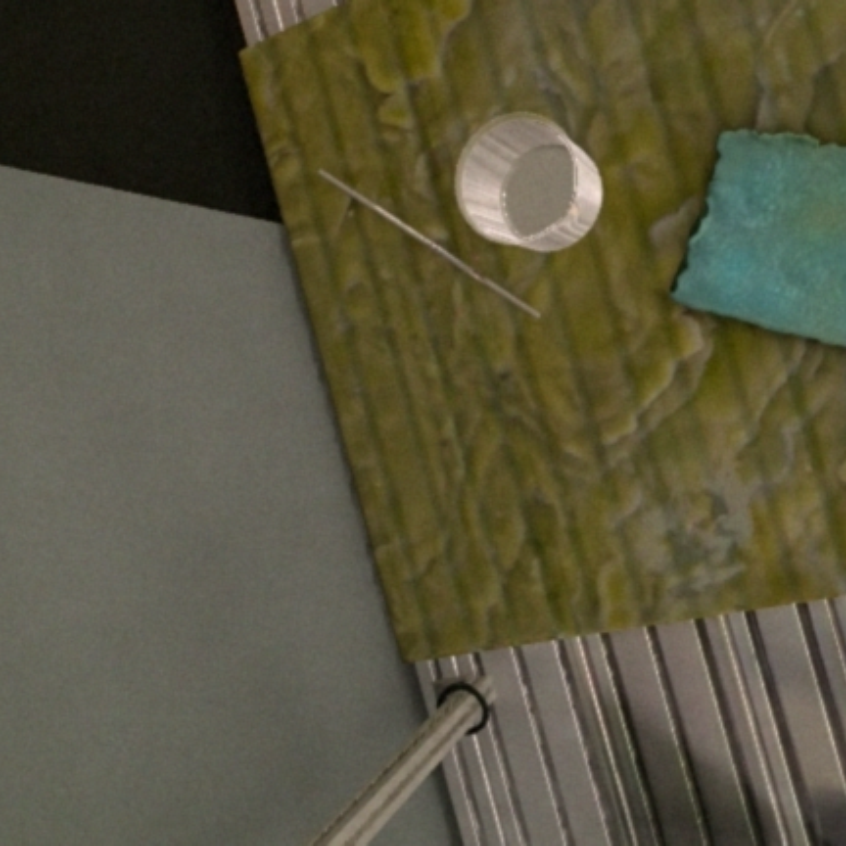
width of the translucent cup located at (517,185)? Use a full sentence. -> Edge to edge, the translucent cup located at (517,185) spans 3.7 inches.
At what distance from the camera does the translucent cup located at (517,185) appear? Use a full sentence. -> The depth of the translucent cup located at (517,185) is 35.3 inches.
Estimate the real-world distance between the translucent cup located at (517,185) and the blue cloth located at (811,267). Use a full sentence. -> The segment joining the translucent cup located at (517,185) and the blue cloth located at (811,267) has a length of 9.6 inches.
